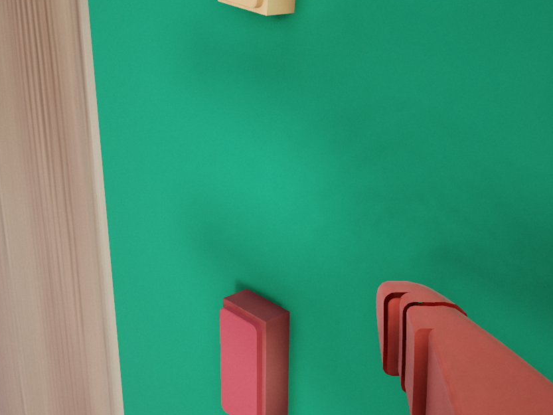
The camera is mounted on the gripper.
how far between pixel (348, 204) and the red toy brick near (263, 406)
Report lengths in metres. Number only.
0.058
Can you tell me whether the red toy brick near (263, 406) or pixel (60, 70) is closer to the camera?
red toy brick near (263, 406)
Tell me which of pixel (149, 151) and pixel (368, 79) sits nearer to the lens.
pixel (368, 79)
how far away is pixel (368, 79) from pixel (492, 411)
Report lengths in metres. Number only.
0.087
